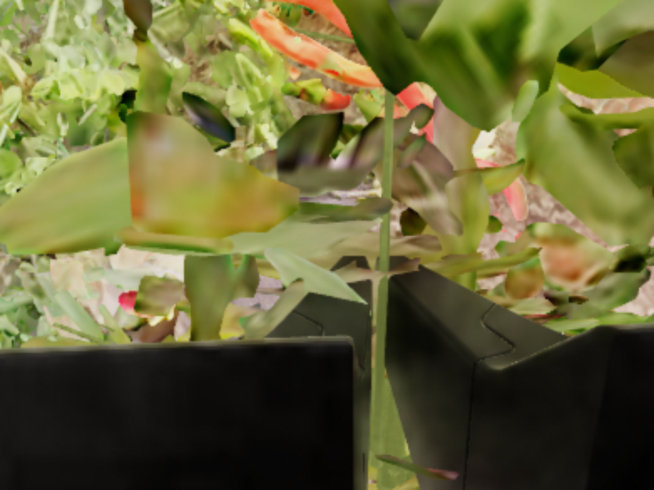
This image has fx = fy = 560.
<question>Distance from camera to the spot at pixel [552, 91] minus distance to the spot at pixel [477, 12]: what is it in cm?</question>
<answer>5.1</answer>
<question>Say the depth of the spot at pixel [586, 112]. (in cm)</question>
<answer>11.1</answer>
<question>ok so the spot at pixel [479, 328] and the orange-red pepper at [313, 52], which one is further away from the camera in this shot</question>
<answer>orange-red pepper at [313, 52]</answer>
